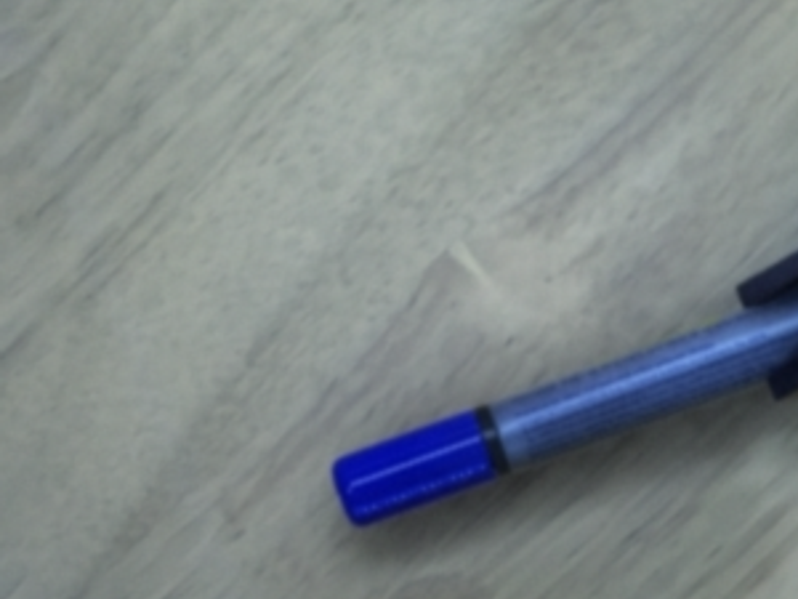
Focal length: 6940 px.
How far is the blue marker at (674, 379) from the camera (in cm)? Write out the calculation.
True size: about 1.8 cm
Edges: (659, 338), (686, 412)
Size in pixels = sqrt((686 - 659)^2 + (412 - 338)^2) = 79 px
Depth = focal length * true size / size in pixels = 6940 * 1.8 / 79 = 158.1 cm
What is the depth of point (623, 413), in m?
1.607
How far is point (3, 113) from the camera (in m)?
1.648
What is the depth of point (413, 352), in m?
1.640
